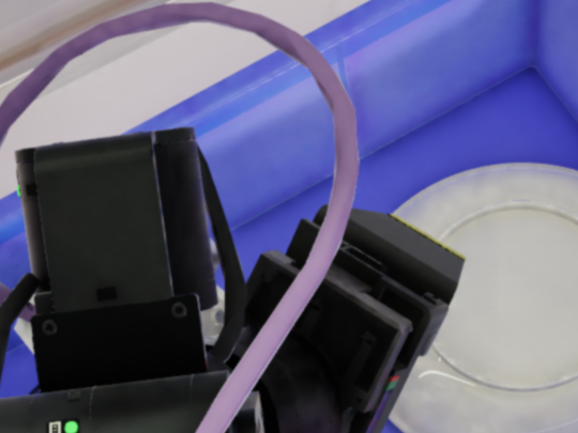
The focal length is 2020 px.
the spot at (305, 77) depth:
86 centimeters.
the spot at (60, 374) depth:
59 centimeters.
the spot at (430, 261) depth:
72 centimeters.
